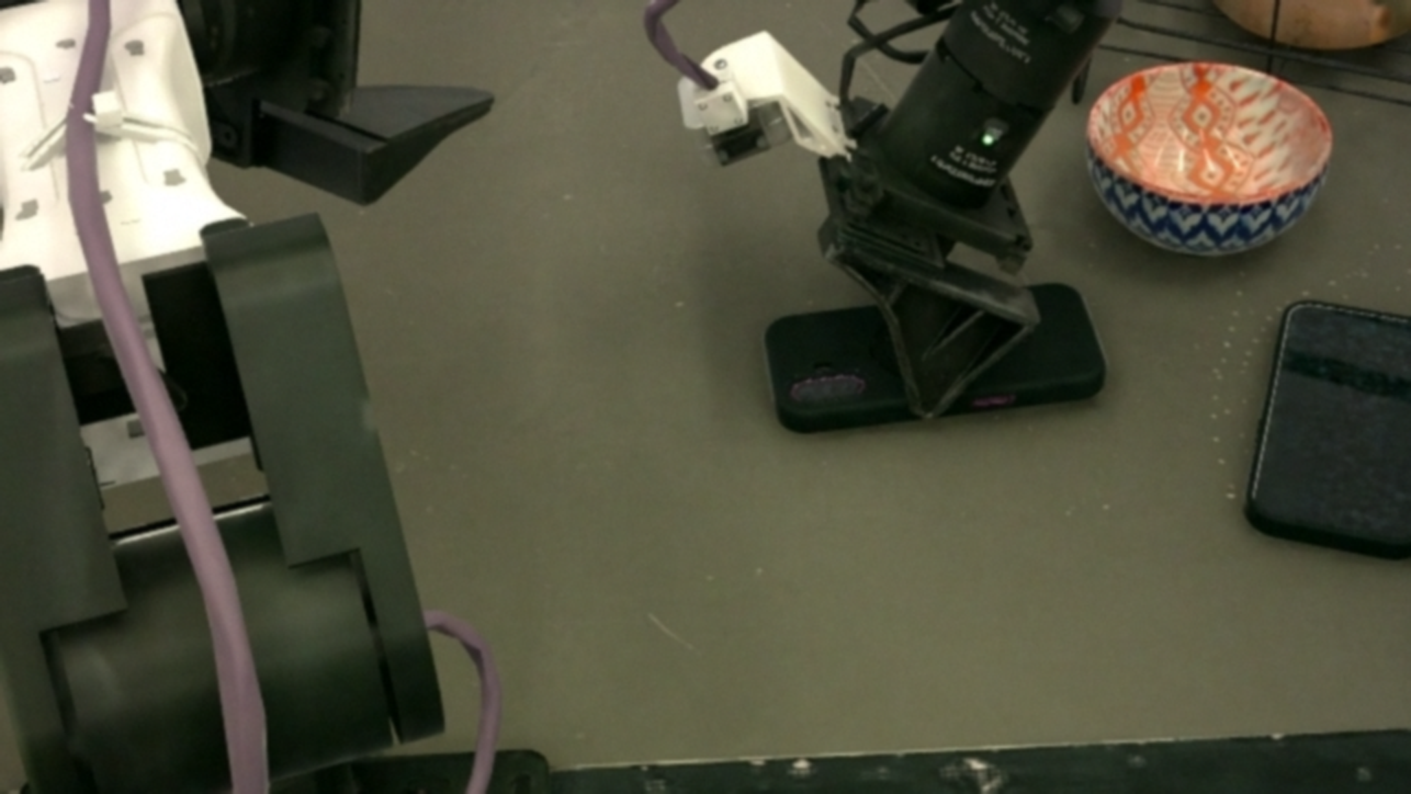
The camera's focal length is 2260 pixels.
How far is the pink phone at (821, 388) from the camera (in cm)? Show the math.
Actual size ~ 3.3 cm
Endpoints: (790, 393), (863, 383)
Size in the image = sqrt((863 - 790)**2 + (393 - 383)**2) = 74 px
Depth = focal length * actual size / size in the image = 2260 * 3.3 / 74 = 100.8 cm
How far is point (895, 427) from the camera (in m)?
1.026
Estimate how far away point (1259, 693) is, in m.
0.900
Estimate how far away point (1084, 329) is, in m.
1.040
